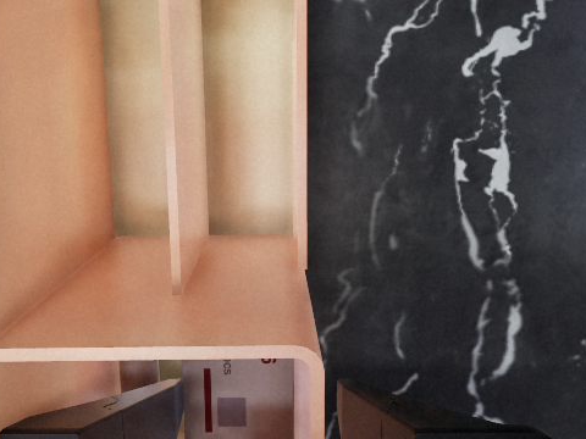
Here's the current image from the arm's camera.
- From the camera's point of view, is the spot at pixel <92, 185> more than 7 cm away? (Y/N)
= Y.
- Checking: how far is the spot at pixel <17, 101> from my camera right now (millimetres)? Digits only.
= 113
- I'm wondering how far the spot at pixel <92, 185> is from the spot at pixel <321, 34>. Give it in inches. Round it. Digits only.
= 3
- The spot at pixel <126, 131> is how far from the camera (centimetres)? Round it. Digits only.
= 17
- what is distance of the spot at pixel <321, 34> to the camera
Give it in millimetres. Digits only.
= 174
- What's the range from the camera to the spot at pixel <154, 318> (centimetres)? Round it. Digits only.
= 11
